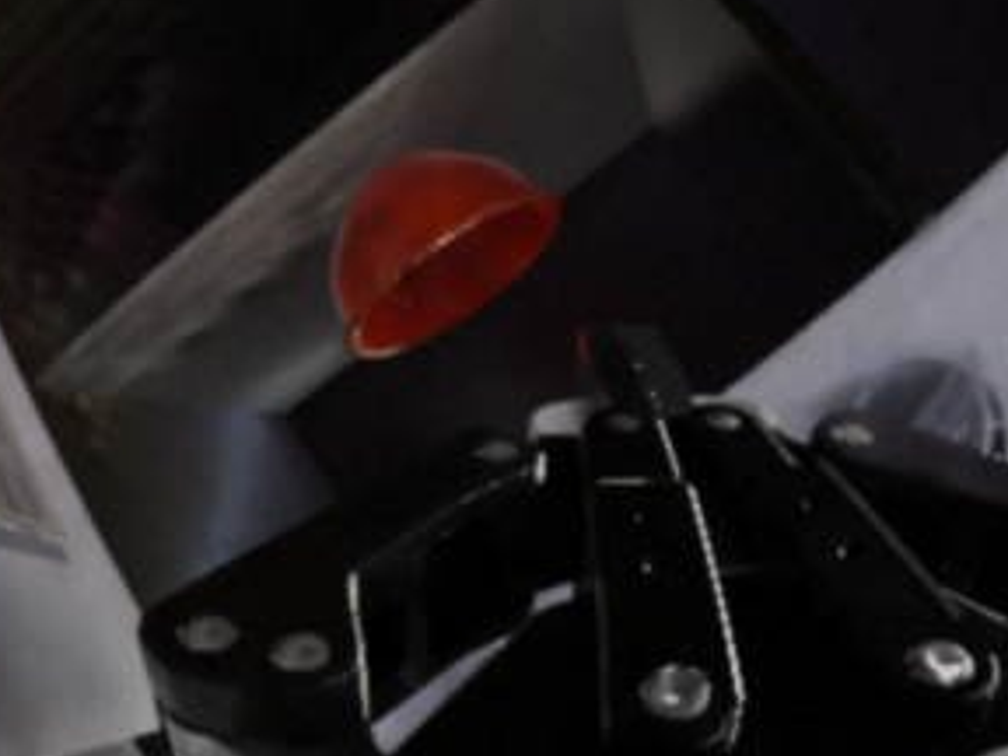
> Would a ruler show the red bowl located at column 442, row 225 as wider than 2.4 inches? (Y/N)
Y.
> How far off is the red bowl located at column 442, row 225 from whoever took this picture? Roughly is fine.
14 inches.
